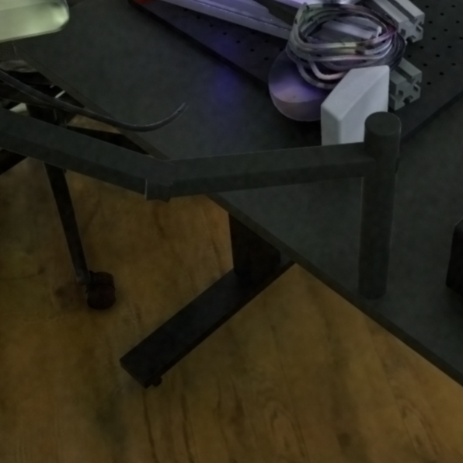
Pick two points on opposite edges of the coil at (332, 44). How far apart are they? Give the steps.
True size ≈ 12.8 cm
Edges: (291, 31), (398, 65)
Size in the image = √((398 − 291)² + (65 − 31)²) = 112 px
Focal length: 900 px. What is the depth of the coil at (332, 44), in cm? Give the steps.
Distance = focal length × true size ÷ size in the image = 900 × 12.8 ÷ 112 = 102.9 cm
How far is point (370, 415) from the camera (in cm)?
160.4
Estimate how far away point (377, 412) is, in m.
1.61
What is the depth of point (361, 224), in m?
0.81
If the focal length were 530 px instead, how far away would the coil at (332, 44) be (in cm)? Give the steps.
Distance = focal length × true size ÷ size in the image = 530 × 12.8 ÷ 112 = 60.6 cm
